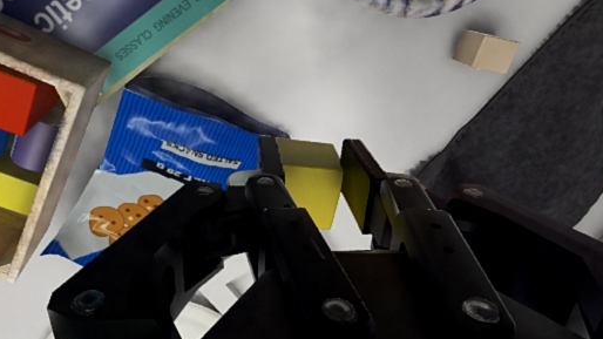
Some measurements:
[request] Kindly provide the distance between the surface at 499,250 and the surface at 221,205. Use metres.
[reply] Somewhere around 0.082 m.
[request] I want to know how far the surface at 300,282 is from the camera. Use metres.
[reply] 0.081 m, roughly.
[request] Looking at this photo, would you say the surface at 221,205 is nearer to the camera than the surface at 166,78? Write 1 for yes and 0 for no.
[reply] 1
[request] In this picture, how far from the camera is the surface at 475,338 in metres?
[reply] Roughly 0.076 m.
